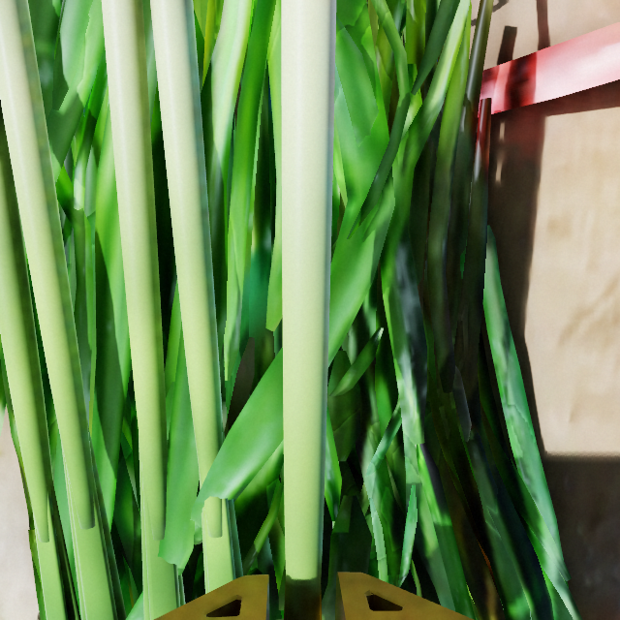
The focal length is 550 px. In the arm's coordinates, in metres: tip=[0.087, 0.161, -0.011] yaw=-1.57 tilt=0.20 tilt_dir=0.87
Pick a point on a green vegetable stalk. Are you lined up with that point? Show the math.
Green vegetable stalk: at (150, 443)
Going straight down, the gripper lands at: (330, 433)
Gap right in the image ≈ -0.035 m
Gap up in the image ≈ 0.014 m
Image right, in the arm's axes = (cos(yaw), sin(yaw)) = (cos(-1.57), sin(-1.57)) = (0.001, -1.000)
Image up, in the arm's axes = (-sin(yaw), cos(yaw)) = (1.000, 0.001)
Move = gap right × image right + gap up × image up = -0.035 × (0.001, -1.000) + 0.014 × (1.000, 0.001) = (0.014, 0.035) m
Goal = tip + move = (0.087, 0.161) + (0.014, 0.035) = (0.101, 0.196) m
Distance to move = √(0.014² + 0.035²) = 0.038 m
Lined up (within 0.02 m)? 0.038 ≥ 0.02, so no
